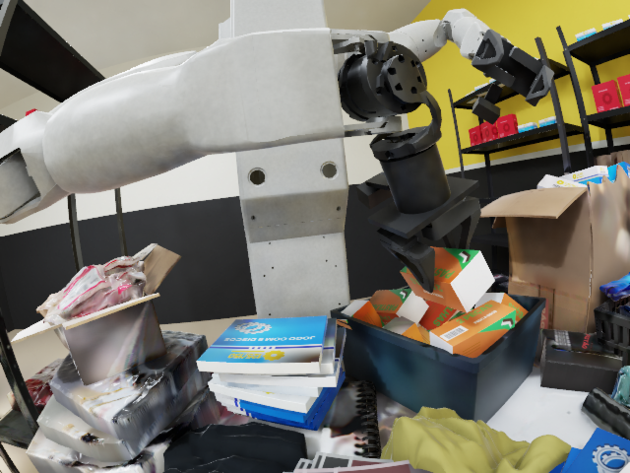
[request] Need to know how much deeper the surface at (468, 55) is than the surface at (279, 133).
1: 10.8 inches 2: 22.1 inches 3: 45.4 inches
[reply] 1: 10.8 inches
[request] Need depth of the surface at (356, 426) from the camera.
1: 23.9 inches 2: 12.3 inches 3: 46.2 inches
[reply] 2: 12.3 inches
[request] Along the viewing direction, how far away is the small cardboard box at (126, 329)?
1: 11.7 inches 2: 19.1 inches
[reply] 1: 11.7 inches
